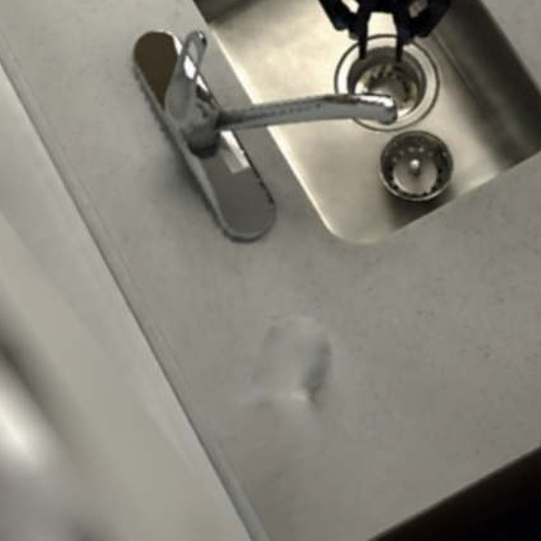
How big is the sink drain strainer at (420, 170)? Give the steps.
Real size ≈ 8.2 cm
Edges: (389, 139), (441, 192)
Size in pixels = √((441 - 389)² + (192 - 139)²) = 74 px
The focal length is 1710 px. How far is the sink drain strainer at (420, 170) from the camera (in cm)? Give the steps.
Distance = focal length · real size / size in pixels = 1710 · 8.2 / 74 = 189.5 cm
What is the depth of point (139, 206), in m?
1.782
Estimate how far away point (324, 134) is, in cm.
194.2
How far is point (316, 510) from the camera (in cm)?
164.8
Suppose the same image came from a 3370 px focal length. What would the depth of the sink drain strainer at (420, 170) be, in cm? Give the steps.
Distance = focal length · real size / size in pixels = 3370 · 8.2 / 74 = 373.4 cm
